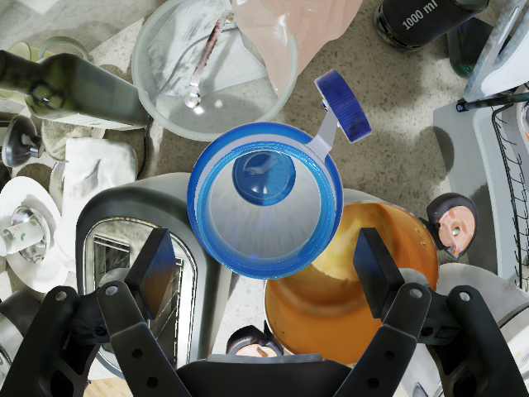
Q1. Which way and how far, horizontally and vertically, to line the fingers up with the dark bottle located at <43, 84>? Reply in plain English.
A1. 190 mm left and 87 mm up to line up with the dark bottle located at <43, 84>.

Q2. Which way is pixel <129, 34> from the gripper, left or right? Reply in plain English.
A2. From what I can see, left.

Q3. How far does the arm still need to advance before the fingertips are even with the dark bottle located at <43, 84>? Reply in plain English.
A3. Something like 80 mm.

